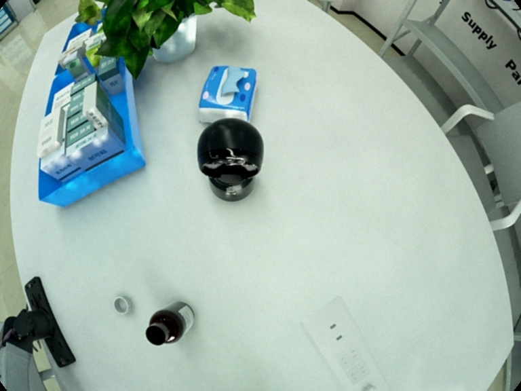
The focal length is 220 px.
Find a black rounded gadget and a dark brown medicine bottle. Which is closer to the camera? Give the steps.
Black rounded gadget: pixel (235, 146), depth: about 24.8 cm
Dark brown medicine bottle: pixel (174, 324), depth: about 22.4 cm
Depths: 22.4 < 24.8
Answer: dark brown medicine bottle
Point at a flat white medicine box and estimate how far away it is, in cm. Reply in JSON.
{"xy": [48, 125], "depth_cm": 27.7}
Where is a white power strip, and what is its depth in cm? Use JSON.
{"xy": [331, 332], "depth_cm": 31.1}
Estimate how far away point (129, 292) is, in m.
0.30
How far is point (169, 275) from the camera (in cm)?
32.2
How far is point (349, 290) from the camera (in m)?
0.34
